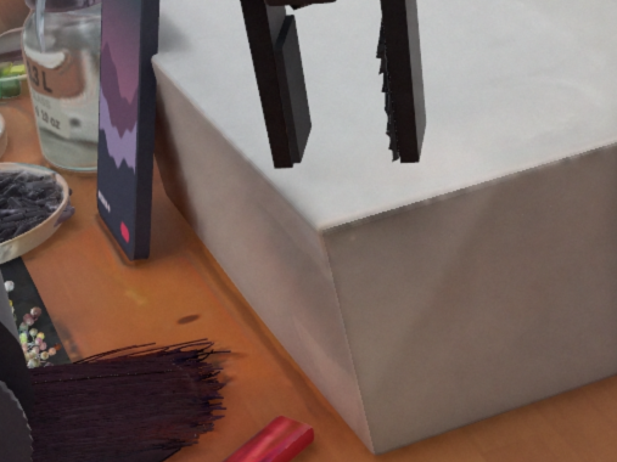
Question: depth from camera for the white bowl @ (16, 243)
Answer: 91.9 centimetres.

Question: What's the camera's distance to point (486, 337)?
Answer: 71.4 centimetres.

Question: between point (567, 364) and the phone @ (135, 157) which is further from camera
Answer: The phone @ (135, 157).

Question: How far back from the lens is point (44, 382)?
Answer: 77.0 centimetres.

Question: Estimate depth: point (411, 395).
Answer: 71.3 centimetres.

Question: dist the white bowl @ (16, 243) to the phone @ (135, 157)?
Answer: 9.2 centimetres.

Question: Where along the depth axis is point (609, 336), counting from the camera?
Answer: 73.5 centimetres.

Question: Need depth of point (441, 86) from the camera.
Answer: 77.0 centimetres.

